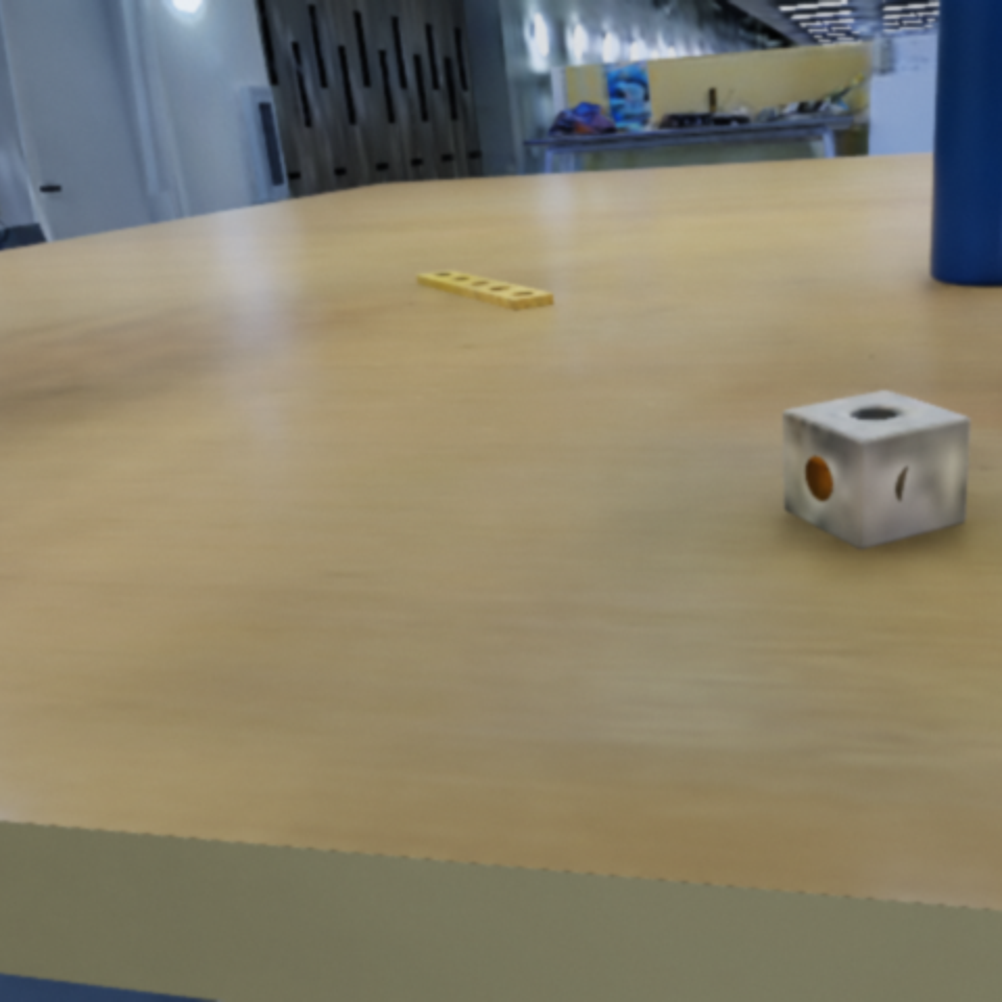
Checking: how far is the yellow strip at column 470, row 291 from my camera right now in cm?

It's 59.6 cm away.

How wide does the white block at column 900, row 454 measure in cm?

4.1 cm or so.

